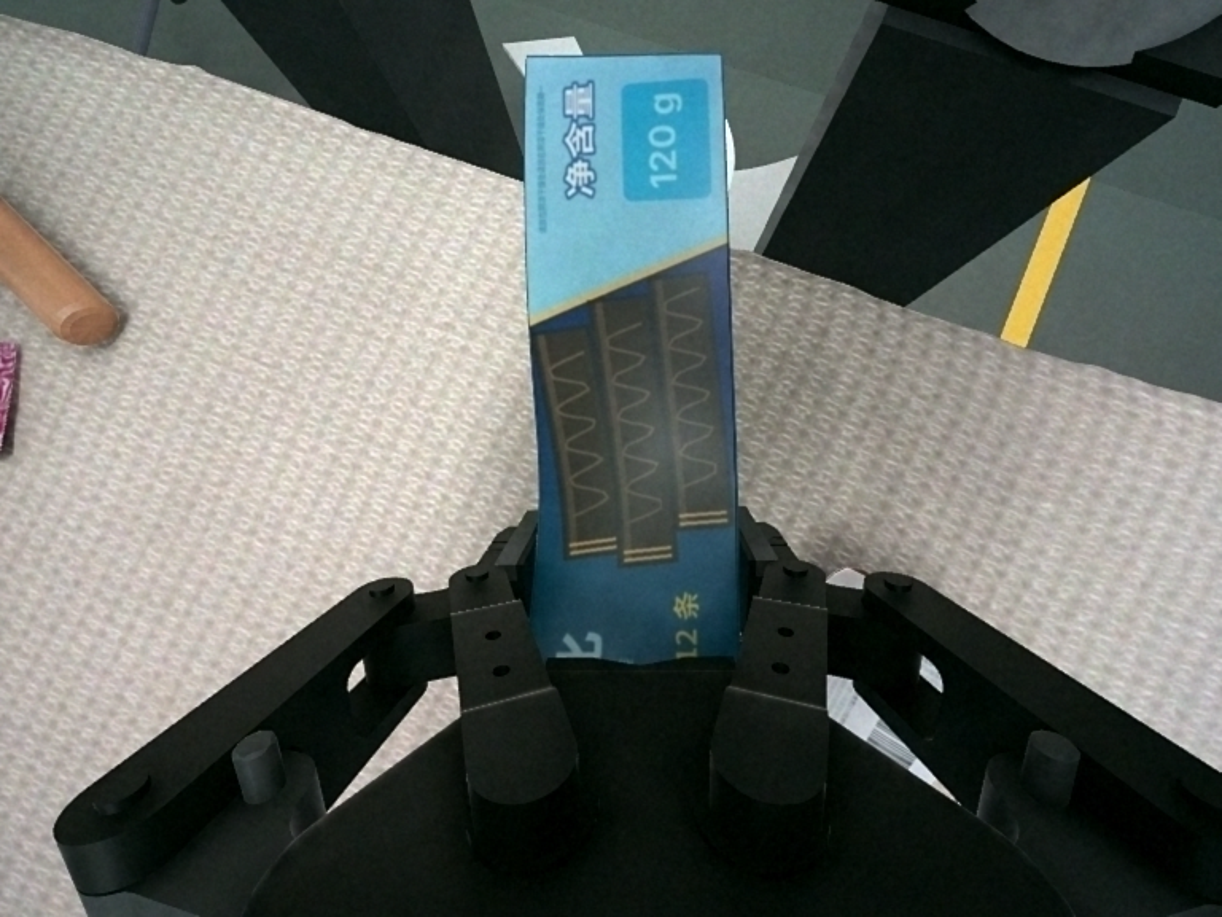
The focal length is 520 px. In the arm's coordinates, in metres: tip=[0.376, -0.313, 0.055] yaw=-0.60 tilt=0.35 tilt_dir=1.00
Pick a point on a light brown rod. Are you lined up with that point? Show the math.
Light brown rod: pixel (72, 317)
Going straight down, the gripper lands at: (635, 540)
Offset right in the picture ≈ -0.251 m
Offset up in the picture ≈ 0.099 m
Picture right, in the arm's axes = (cos(yaw), sin(yaw)) = (cos(-0.60), sin(-0.60)) = (0.825, -0.565)
Picture up, in the arm's axes = (-sin(yaw), cos(yaw)) = (0.565, 0.825)
Move = offset right × picture right + offset up × picture up = -0.251 × (0.825, -0.565) + 0.099 × (0.565, 0.825) = (-0.151, 0.223) m
Goal = tip + move = (0.376, -0.313) + (-0.151, 0.223) = (0.225, -0.090) m
Length of the move = √((-0.151)² + 0.223²) = 0.269 m
Lined up (within 0.02 m)? 0.269 ≥ 0.02, so no
